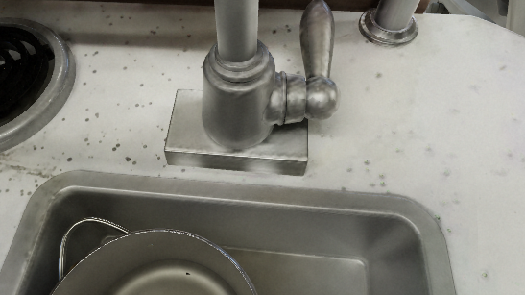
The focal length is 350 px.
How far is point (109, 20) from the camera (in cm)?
29.9
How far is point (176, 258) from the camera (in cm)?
25.8
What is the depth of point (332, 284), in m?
0.255
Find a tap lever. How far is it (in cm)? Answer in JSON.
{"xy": [318, 46], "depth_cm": 19.8}
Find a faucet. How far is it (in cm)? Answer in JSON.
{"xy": [240, 5], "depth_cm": 14.1}
